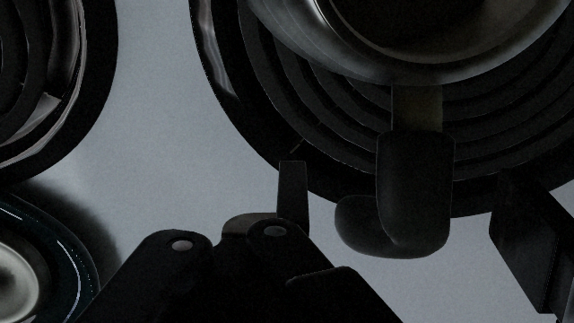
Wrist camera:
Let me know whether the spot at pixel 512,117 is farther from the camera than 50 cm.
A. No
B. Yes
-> A
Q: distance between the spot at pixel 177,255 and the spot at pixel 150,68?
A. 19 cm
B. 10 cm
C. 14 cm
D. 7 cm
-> A
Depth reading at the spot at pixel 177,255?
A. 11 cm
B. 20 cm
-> A
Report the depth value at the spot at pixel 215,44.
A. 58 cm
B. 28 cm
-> B
